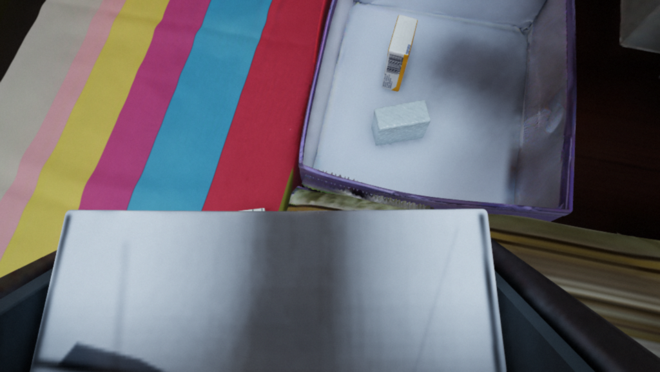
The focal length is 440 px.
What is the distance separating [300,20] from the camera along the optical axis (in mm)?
447

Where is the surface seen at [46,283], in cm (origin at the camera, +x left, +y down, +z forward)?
(4.1, 1.4, 6.3)

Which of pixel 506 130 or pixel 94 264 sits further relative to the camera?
pixel 506 130

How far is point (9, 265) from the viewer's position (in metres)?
0.366

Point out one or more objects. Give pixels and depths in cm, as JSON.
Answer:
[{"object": "white foam block", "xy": [401, 121], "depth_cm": 47.3}, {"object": "white rectangular pack", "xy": [398, 44], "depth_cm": 47.2}]

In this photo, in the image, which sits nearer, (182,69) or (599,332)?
(599,332)

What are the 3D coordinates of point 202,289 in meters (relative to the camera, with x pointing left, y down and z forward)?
(0.018, 0.015, 0.062)

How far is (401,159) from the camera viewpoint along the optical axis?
50.7 centimetres

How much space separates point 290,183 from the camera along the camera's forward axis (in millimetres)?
395

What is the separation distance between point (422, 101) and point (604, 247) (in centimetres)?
23.6

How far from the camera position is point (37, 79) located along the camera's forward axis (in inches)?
16.90

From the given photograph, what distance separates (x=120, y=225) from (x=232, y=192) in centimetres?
32.7

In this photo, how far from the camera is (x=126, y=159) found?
1.307 ft

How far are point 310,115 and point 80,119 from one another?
0.218m

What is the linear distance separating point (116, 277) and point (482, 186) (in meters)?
0.479

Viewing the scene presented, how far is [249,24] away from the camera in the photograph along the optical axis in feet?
1.474

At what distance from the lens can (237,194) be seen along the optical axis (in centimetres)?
38.8

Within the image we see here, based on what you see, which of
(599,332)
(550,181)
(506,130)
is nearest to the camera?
(599,332)
